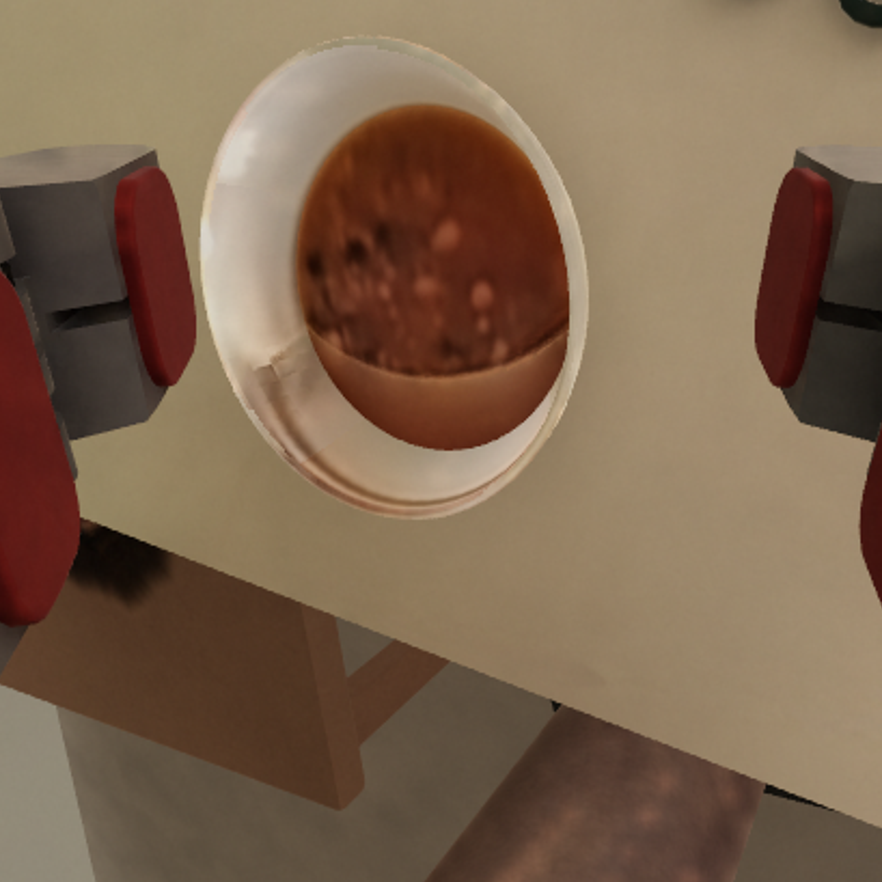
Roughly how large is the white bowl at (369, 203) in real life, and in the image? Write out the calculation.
Real span ≈ 14.8 cm
Edge pixels: (394, 39), (394, 517)
Apparent span = 517 - 39 = 478 px
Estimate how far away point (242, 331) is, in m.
0.294
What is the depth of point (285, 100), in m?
0.249
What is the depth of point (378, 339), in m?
0.292
